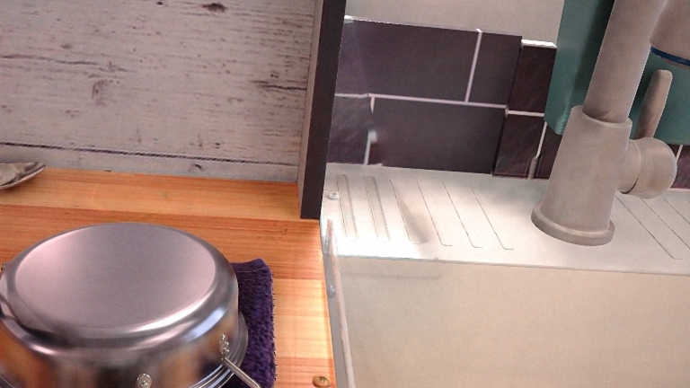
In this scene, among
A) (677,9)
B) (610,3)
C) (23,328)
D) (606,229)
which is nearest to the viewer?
(23,328)

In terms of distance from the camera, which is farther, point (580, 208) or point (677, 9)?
point (580, 208)

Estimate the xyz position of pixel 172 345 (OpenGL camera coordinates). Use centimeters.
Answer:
(-5.8, -5.1, -23.8)

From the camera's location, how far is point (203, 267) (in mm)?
273

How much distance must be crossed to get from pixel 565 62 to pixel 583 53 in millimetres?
22

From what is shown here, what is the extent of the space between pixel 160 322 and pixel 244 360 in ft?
0.154

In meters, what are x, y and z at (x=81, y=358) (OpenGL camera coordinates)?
(-0.085, -0.053, -0.228)

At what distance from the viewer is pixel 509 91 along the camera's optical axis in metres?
0.476

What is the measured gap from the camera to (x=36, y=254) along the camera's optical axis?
0.881 ft

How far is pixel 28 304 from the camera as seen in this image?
240mm

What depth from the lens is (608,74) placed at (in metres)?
0.394

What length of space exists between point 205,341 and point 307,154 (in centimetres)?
16.6

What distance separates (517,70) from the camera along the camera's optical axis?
464 millimetres

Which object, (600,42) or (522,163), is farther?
(522,163)

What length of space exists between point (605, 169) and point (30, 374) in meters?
0.317

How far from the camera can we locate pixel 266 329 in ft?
0.966

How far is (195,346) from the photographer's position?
24.5 cm

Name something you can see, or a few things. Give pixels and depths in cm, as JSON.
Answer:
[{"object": "tap lever", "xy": [658, 170], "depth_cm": 41.4}, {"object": "utensil", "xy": [14, 173], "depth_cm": 41.3}]
